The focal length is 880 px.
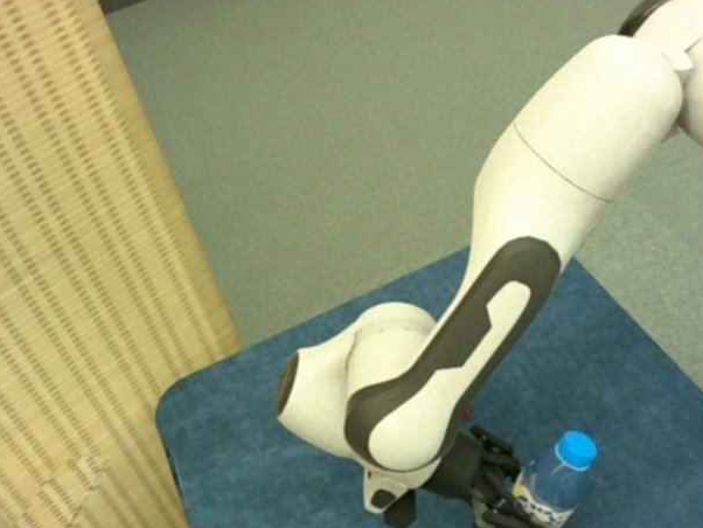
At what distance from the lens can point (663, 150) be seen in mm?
2675

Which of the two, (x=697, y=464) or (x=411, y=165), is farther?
(x=411, y=165)

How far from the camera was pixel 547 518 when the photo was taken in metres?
0.948

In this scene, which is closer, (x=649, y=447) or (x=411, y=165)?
(x=649, y=447)

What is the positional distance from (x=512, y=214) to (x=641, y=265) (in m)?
1.777

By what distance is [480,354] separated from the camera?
736mm

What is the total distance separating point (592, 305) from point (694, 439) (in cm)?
26.7

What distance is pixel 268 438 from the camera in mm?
1287

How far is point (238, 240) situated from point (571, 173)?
6.901 feet

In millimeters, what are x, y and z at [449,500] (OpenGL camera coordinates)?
(130, -315, -1165)

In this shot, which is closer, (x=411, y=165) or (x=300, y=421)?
(x=300, y=421)

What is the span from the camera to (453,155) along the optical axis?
111.62 inches

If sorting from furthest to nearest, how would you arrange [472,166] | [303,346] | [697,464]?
[472,166]
[303,346]
[697,464]

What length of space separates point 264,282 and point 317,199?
1.223ft

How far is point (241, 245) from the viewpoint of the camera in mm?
2716

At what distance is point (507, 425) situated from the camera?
123.0 cm

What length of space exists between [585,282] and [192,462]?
26.29 inches

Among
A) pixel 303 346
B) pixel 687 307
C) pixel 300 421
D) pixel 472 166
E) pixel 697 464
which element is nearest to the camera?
pixel 300 421

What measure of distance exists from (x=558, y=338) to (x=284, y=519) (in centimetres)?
48.6

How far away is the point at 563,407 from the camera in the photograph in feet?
4.052

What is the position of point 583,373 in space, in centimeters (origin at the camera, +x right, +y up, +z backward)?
(33.5, -15.8, -126.9)

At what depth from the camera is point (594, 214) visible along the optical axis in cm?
73.0

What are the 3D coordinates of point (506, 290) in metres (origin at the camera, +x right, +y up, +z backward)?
(0.126, -0.021, -0.714)
